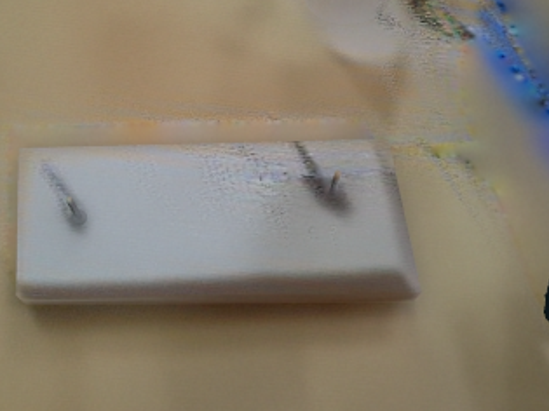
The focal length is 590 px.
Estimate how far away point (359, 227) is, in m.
0.321
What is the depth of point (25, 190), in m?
0.347
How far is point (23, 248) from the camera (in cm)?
32.8
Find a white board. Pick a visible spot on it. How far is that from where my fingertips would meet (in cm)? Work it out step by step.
Where the fingertips would meet: pixel (216, 236), depth ≈ 7.8 cm
White board: pixel (290, 215), depth ≈ 32.7 cm
Ahead = object depth − fingertip depth = 32.7 − 7.8 = 24.9 cm
Right of the fingertips ≈ 4.3 cm
Down from the fingertips ≈ 2.0 cm
Total distance = √(ahead² + right² + down²) = √(24.9² + 4.3² + 2.0²) = 25.3 cm
